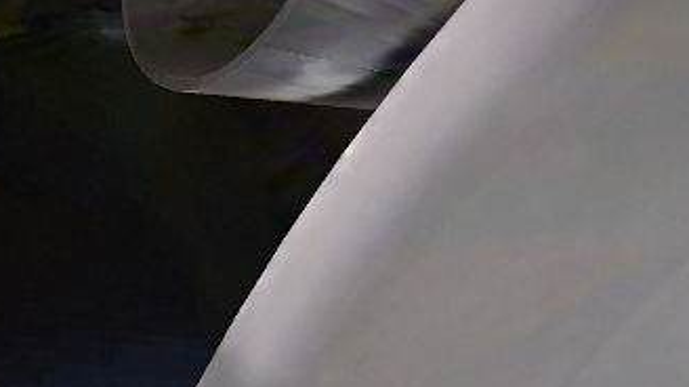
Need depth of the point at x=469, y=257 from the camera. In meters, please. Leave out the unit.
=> 0.080
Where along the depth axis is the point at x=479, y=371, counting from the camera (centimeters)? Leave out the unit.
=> 8.9
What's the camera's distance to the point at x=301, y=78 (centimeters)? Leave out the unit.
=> 23.6
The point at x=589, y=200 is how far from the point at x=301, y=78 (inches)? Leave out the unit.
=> 6.4
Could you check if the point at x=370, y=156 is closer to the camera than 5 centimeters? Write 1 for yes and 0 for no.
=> 0
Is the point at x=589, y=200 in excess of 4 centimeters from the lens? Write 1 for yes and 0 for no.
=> 1
